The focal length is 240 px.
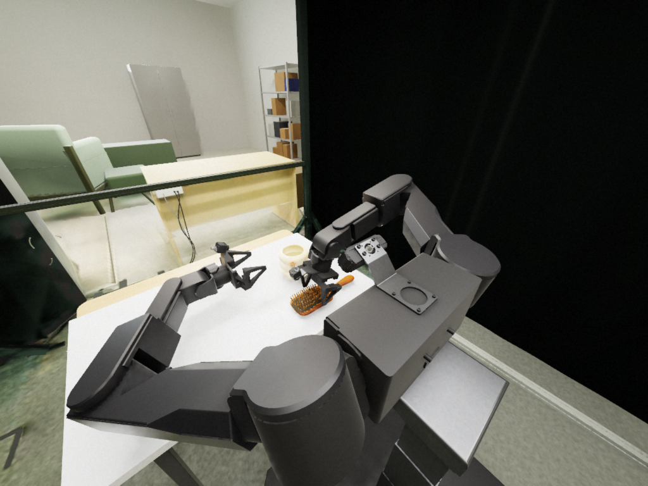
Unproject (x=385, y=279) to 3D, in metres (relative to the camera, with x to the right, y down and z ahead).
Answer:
(0.102, 0.060, 0.391)

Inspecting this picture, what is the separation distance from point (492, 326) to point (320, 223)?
1.636 metres

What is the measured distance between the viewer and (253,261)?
0.933 metres

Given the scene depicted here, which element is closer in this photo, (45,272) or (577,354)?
(577,354)

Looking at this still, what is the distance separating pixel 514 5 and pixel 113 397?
1858mm

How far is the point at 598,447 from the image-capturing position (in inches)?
39.63

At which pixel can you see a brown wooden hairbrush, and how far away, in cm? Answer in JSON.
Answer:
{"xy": [314, 302], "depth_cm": 71.3}

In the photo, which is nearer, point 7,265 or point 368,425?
point 368,425

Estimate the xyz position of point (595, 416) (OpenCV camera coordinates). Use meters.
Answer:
(1.277, 0.815, 1.108)

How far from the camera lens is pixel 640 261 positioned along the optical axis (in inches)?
37.18

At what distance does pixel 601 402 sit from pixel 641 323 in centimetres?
47.6

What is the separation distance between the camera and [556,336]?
4.101ft

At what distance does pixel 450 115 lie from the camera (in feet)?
4.587

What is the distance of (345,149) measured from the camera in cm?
200.1

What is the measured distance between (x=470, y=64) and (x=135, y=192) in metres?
1.915

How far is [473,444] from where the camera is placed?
0.301 m

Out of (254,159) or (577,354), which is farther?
(254,159)

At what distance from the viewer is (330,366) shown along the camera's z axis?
257 mm
